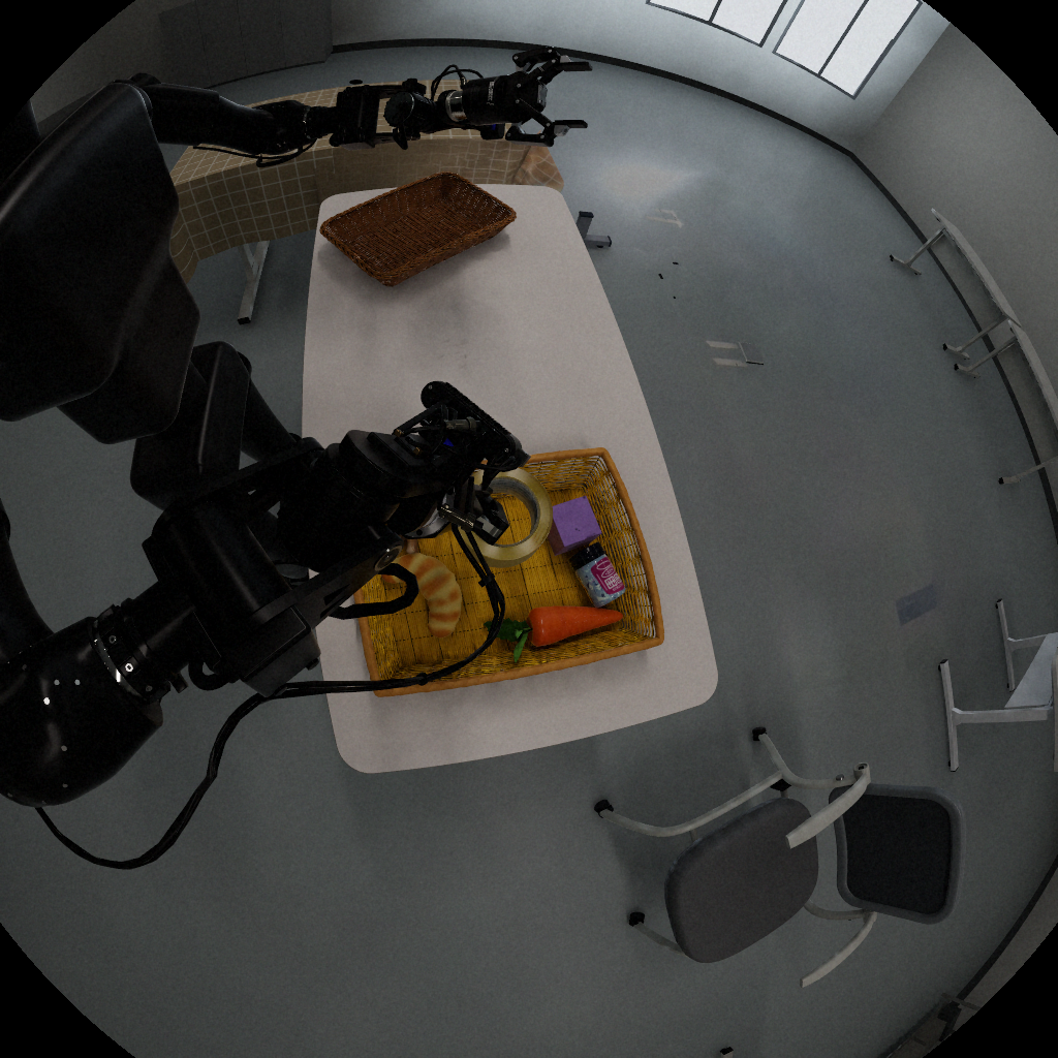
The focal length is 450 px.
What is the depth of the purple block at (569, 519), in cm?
64.7
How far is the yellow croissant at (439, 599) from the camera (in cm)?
59.3
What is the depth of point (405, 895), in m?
1.062
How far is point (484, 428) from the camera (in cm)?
31.9
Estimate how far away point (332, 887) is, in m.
1.024
